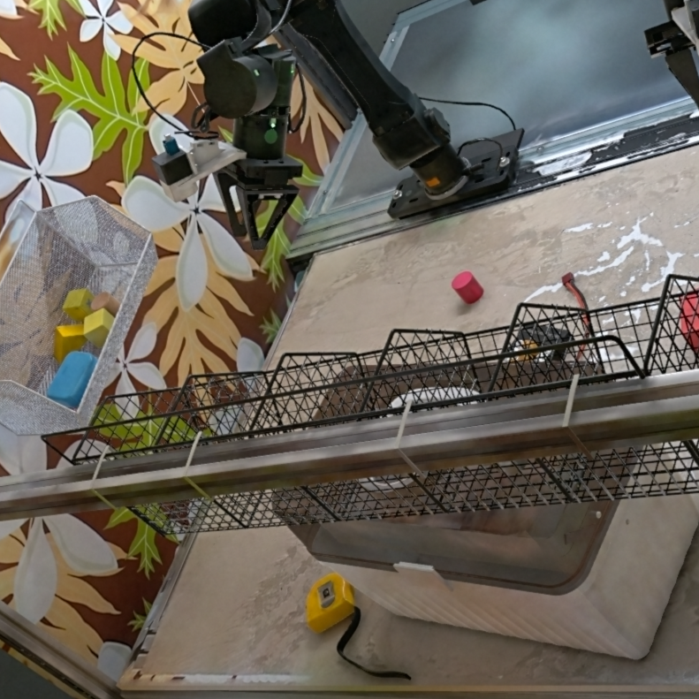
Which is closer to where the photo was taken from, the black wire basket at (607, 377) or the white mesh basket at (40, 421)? black wire basket
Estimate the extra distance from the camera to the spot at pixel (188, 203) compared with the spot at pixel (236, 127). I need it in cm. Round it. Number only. 44
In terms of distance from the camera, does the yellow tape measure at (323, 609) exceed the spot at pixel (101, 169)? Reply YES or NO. NO.
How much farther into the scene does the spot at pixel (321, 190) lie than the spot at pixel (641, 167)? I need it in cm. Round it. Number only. 45
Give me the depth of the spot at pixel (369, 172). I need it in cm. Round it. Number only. 192
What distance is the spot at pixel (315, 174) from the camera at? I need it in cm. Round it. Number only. 198
